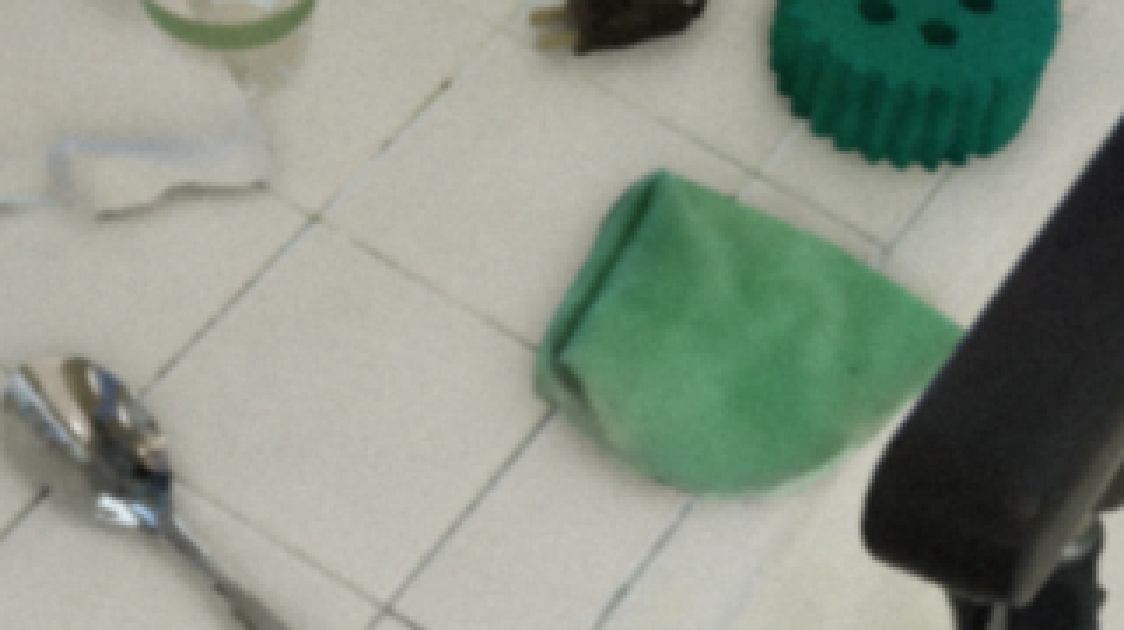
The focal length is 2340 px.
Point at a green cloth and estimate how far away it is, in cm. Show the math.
Position in the image: (684, 334)
Edges: (574, 279), (878, 431)
Size in the image = √((878 - 574)² + (431 - 279)²) = 340 px
Actual size ≈ 11.3 cm
Depth = focal length × actual size / size in the image = 2340 × 11.3 / 340 = 77.8 cm
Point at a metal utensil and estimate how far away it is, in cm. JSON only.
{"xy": [92, 456], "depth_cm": 74.2}
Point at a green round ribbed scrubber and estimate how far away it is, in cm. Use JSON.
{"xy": [905, 78], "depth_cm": 81.3}
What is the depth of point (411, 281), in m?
0.796
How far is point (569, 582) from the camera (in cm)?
74.0
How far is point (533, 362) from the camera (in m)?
0.783
